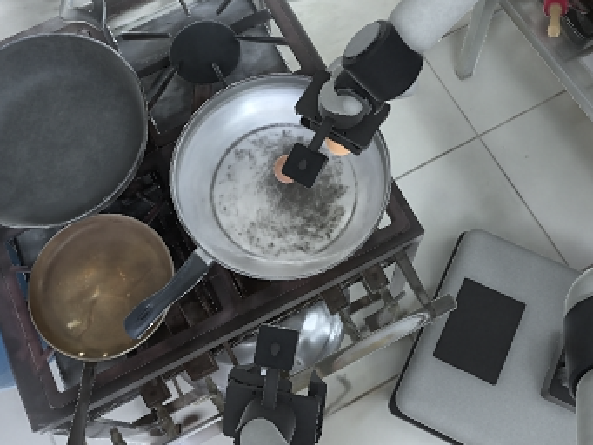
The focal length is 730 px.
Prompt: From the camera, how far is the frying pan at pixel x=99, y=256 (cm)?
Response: 113.8

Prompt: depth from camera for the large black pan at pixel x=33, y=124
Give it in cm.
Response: 119.5

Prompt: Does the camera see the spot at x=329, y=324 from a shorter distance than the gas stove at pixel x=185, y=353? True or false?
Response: false

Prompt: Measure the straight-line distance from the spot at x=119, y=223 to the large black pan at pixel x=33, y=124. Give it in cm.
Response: 23.2

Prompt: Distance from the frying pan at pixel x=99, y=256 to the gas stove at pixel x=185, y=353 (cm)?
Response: 20.4

